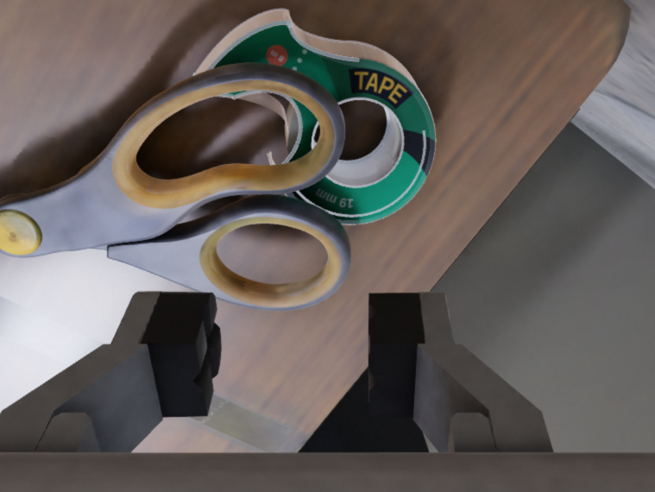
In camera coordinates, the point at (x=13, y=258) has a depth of 25.5 centimeters.
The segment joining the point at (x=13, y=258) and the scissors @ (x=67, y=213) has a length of 4.7 centimeters.
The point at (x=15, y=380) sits 27.7 centimeters from the camera.
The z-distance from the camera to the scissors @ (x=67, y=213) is 22.2 centimeters.
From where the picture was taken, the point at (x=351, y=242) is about 26.6 centimeters away.
